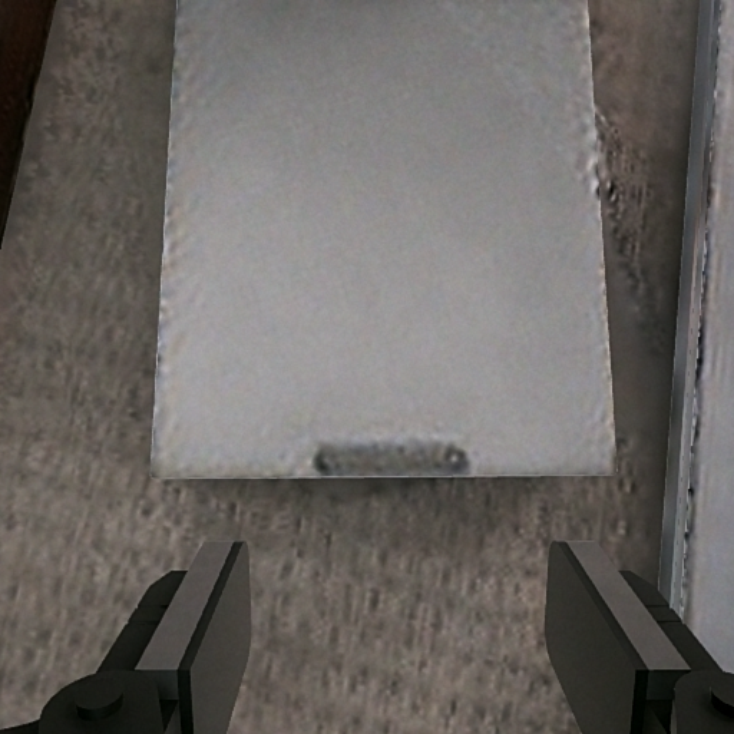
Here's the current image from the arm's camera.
Prompt: Where along the depth axis is the white box at (409,187), counting from the camera? Tell me briefly.
Response: About 14.6 cm from the camera.

Prompt: Where along the depth axis is the spot at pixel (400,278), counting from the camera? Tell me briefly.
Response: About 14.3 cm from the camera.

Prompt: Where along the depth axis is the spot at pixel (350,108), counting from the camera? Tell me briefly.
Response: About 14.7 cm from the camera.

